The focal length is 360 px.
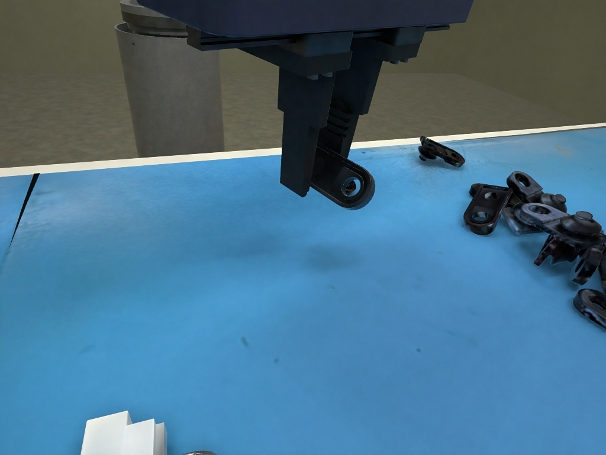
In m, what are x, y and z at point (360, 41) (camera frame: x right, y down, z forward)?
(0.025, -0.080, 0.156)

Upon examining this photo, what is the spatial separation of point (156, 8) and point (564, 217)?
22.5 centimetres

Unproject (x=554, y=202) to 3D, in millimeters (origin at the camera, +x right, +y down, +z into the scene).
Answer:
(167, -17, 243)

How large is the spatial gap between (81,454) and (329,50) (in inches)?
5.75

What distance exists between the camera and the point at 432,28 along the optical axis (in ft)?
0.571

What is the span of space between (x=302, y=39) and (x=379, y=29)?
0.158 ft

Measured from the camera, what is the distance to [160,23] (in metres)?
0.537

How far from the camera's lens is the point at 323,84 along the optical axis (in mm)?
139

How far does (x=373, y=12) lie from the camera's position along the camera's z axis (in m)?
0.122

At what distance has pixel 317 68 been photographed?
12.3 cm

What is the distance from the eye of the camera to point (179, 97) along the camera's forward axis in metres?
0.590

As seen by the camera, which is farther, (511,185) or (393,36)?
(511,185)

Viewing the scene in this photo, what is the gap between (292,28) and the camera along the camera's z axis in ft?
0.331

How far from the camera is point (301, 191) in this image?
0.176 m

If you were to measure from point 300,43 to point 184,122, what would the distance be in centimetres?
55.1

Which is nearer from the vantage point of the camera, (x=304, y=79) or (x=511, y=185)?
(x=304, y=79)

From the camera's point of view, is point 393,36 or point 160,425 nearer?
point 160,425

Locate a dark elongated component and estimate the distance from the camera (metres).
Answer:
(571, 226), 0.201 metres

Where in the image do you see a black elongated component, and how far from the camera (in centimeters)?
[332, 170], 17.7 centimeters
